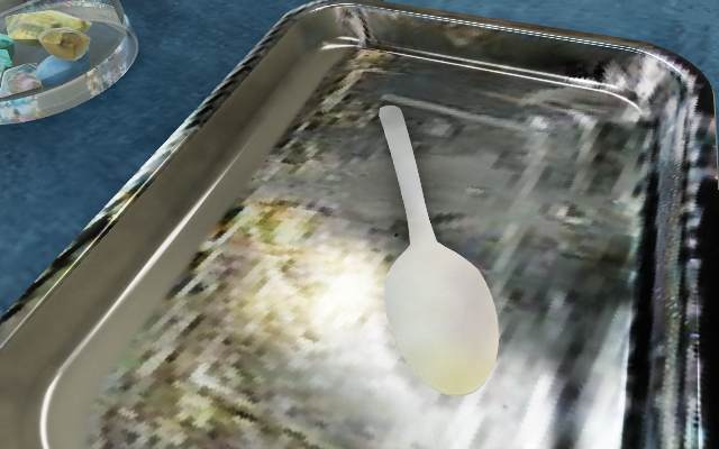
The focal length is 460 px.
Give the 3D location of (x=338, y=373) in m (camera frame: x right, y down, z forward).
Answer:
(-0.006, 0.044, 0.138)

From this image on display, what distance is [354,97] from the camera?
0.721ft

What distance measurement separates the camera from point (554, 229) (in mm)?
166

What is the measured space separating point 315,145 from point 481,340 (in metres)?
0.109

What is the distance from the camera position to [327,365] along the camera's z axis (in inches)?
5.49

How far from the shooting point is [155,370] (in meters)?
0.141

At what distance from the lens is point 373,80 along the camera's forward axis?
0.745 ft

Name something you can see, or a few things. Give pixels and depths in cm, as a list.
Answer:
- white spoon (436,302): 14.7 cm

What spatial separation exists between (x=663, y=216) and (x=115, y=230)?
187 mm

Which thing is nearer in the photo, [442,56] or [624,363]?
[624,363]

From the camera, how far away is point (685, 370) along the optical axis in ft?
0.387

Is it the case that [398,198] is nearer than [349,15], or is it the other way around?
[398,198]

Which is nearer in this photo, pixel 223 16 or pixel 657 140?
pixel 657 140

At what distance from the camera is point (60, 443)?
13.0 cm

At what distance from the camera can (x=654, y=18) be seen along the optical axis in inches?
9.79

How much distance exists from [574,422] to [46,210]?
0.665 ft

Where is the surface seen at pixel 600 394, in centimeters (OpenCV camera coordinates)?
(6.7, 4.8, 13.0)

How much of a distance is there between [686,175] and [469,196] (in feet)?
0.238
